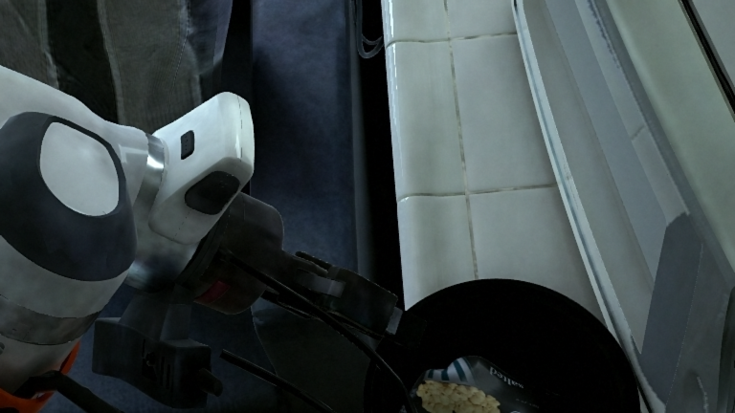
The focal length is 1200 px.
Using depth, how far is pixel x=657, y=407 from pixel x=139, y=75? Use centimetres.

About 76.9 cm.

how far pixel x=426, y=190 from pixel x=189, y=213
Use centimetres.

About 29.9 cm.

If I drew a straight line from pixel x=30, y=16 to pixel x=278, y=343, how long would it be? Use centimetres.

About 45.6 cm.

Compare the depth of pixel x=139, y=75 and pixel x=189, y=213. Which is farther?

Pixel x=139, y=75.

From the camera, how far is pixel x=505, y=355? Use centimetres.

About 86.6 cm.

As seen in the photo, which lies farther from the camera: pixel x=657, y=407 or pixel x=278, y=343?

Pixel x=278, y=343.

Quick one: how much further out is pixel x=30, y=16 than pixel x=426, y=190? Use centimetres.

About 38.8 cm.

